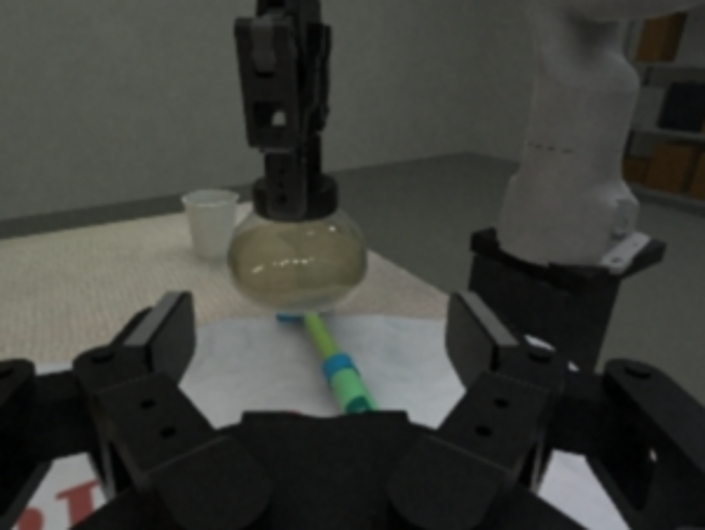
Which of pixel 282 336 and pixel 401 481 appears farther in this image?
pixel 282 336

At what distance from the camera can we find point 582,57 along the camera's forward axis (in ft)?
1.75

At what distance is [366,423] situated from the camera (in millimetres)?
85

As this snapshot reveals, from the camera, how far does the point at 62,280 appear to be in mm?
548

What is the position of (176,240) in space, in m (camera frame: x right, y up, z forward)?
(-0.270, 0.037, 0.679)

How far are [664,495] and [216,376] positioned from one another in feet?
1.17

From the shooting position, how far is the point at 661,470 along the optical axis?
86mm

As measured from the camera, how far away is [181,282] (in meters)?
0.56

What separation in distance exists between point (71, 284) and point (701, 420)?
1.984 ft

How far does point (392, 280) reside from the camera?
58.8 cm

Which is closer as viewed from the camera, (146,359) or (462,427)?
(462,427)

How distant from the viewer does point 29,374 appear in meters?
0.09

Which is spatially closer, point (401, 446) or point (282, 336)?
point (401, 446)

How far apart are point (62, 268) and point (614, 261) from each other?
0.70 meters

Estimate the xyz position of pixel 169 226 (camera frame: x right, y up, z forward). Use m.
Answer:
(-0.301, 0.062, 0.727)

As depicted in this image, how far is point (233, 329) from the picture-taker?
0.46 meters

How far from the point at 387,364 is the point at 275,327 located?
0.396 feet
